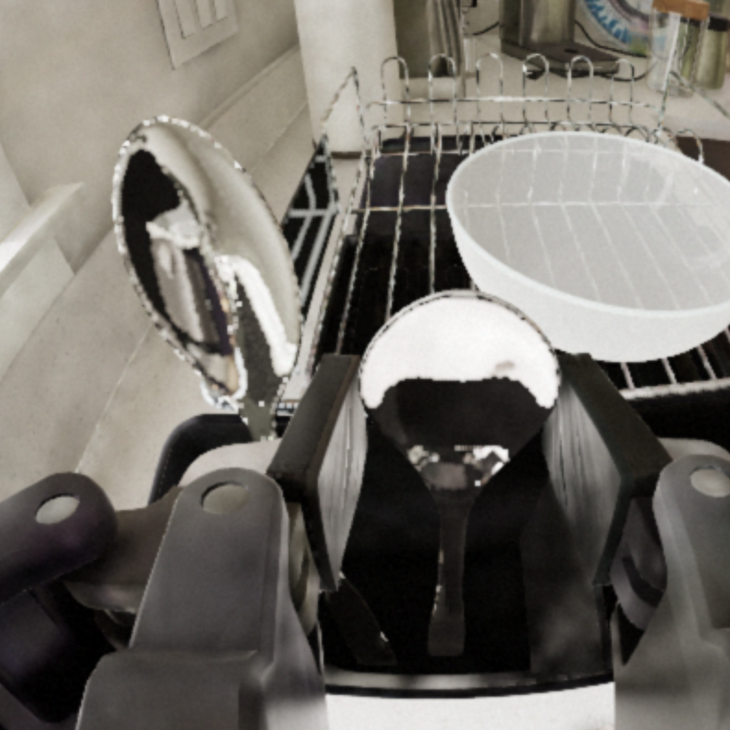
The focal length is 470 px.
quick q: the spoon @ 483,403 farther from cam than the spot at 54,17? Return JSON.
=> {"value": false}
quick q: the dish rack @ 409,252 farther from cam than the spot at 673,503? Return JSON.
=> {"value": true}
quick q: the spot at 183,41 farther from cam than the spot at 135,15? Return JSON.
=> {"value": true}
quick q: the spot at 54,435 farther from cam than the spot at 359,538? Return JSON.
=> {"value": true}
